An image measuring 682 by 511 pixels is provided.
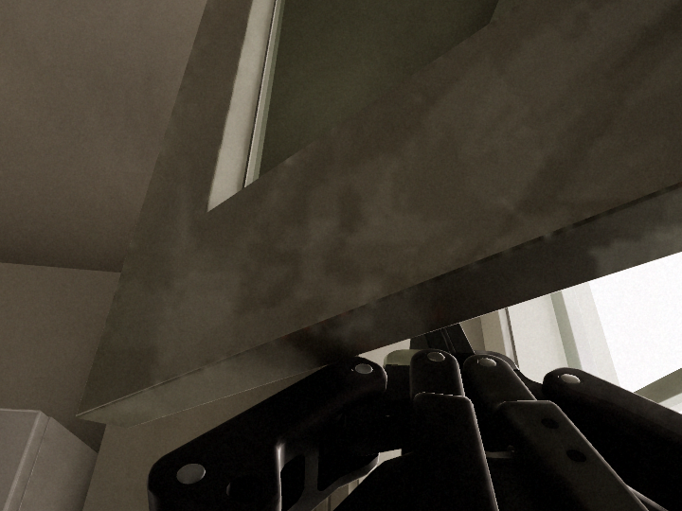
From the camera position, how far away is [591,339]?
1.049m

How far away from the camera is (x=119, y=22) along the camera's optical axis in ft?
4.459

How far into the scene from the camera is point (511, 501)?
0.082m

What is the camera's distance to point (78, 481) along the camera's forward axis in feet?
5.332

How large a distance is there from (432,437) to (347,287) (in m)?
0.032

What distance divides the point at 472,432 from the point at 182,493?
51 millimetres

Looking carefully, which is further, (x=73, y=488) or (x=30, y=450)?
(x=73, y=488)

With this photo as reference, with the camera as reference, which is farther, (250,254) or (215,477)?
(250,254)

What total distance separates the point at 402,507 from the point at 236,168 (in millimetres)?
134

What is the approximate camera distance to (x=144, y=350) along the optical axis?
0.476 feet

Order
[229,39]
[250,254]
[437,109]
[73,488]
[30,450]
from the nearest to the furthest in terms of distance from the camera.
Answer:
1. [437,109]
2. [250,254]
3. [229,39]
4. [30,450]
5. [73,488]

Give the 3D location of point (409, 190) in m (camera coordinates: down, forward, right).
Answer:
(-0.013, 0.098, 0.014)

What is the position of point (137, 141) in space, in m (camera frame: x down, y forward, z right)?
(-0.401, 1.722, -0.713)

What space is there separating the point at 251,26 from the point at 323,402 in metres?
0.186

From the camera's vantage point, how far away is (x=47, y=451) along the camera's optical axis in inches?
54.72

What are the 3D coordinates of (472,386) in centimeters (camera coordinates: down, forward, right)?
(3.2, 11.7, 3.2)

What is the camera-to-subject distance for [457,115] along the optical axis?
9.9 cm

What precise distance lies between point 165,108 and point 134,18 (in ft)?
0.996

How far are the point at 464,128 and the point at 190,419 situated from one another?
1.920m

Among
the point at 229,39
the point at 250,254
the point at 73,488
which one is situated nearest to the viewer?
the point at 250,254

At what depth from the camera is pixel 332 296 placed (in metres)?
0.099

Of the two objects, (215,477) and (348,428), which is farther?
(348,428)

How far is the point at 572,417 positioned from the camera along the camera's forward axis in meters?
0.113
